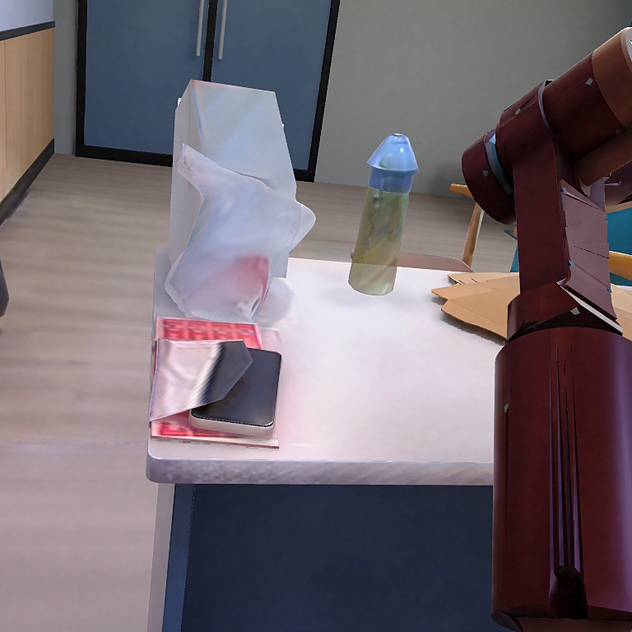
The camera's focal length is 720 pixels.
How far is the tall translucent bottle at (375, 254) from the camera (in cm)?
102.5
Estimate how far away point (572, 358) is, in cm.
27.0
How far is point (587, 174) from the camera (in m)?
0.337
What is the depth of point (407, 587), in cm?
139.1
